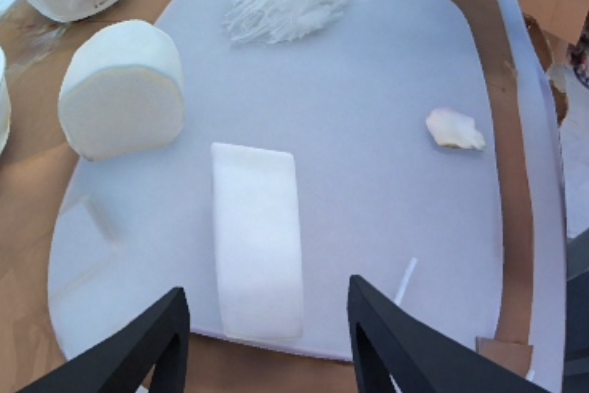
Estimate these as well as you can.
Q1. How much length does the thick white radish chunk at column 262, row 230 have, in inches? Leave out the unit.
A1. 2.3

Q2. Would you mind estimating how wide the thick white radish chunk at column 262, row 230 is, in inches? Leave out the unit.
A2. 0.9

